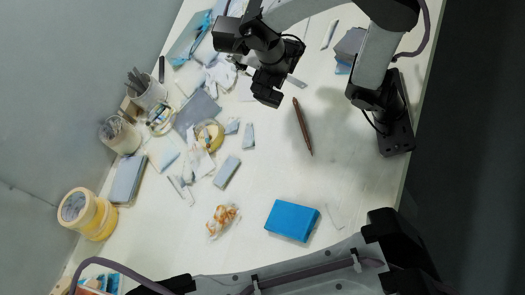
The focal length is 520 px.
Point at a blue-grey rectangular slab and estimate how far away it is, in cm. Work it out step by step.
Position in the image: (124, 168)
Edge pixels: (117, 201), (132, 156)
Size in pixels = sqrt((132 - 117)^2 + (201 - 156)^2) = 47 px
Physical size: about 12.4 cm
Distance from the camera = focal length * physical size / size in pixels = 520 * 12.4 / 47 = 137.2 cm
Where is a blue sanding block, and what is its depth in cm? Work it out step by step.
Position in the image: (292, 223)
Edge pixels: (286, 236), (297, 204)
Size in pixels = sqrt((297 - 286)^2 + (236 - 204)^2) = 34 px
Physical size: about 6.9 cm
Distance from the camera = focal length * physical size / size in pixels = 520 * 6.9 / 34 = 105.5 cm
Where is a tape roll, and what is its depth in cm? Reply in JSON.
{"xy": [220, 136], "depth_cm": 123.2}
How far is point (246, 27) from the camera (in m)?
0.865
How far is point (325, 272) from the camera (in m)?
0.444
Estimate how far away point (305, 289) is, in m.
0.445
